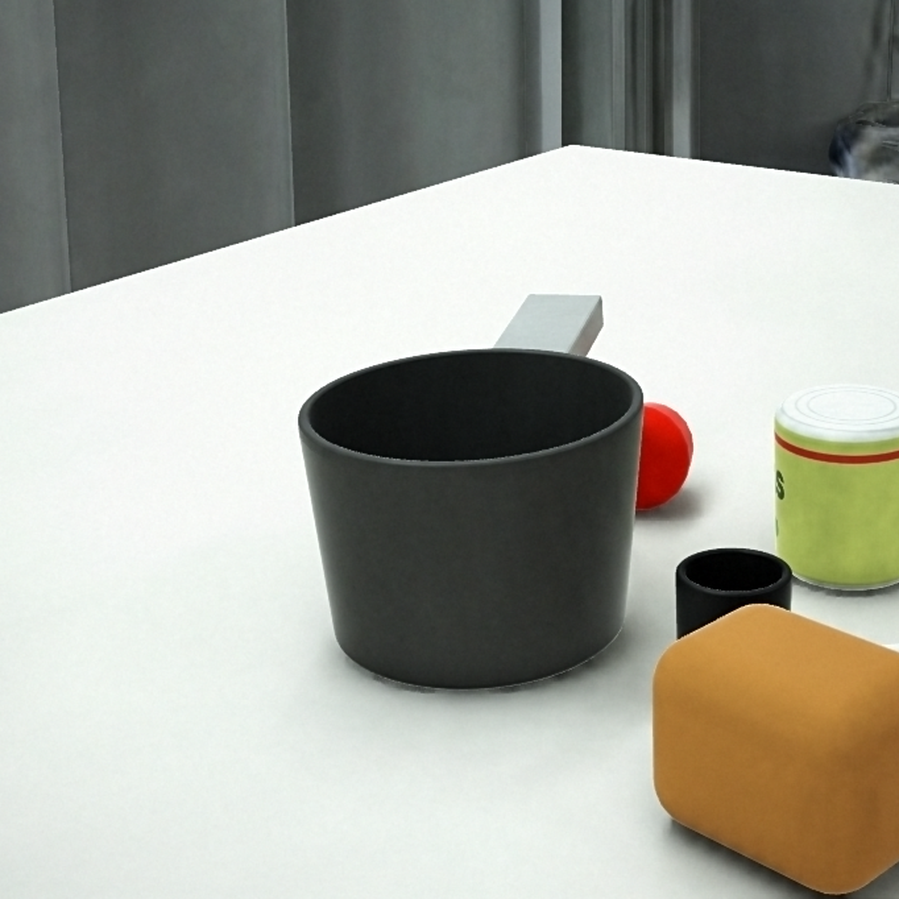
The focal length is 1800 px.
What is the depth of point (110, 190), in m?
1.812
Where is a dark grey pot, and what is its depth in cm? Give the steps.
Position in the image: (434, 522)
Endpoints: (315, 526), (639, 469)
Size in pixels = √((639 − 315)² + (526 − 469)²) = 329 px
Real size ≈ 8.9 cm
Distance = focal length × real size / size in pixels = 1800 × 8.9 / 329 = 48.7 cm
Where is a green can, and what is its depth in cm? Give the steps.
Position in the image: (862, 451)
Endpoints: (849, 383), (849, 590)
Size in pixels = 590 − 383 = 207 px
Real size ≈ 6.4 cm
Distance = focal length × real size / size in pixels = 1800 × 6.4 / 207 = 55.7 cm
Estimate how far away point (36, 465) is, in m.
0.659
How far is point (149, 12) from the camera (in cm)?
178.3
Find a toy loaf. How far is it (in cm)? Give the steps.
Position in the image: (806, 748)
Endpoints: (753, 860), (839, 628)
Size in pixels = √((839 − 753)² + (860 − 628)²) = 247 px
Real size ≈ 5.5 cm
Distance = focal length × real size / size in pixels = 1800 × 5.5 / 247 = 40.1 cm
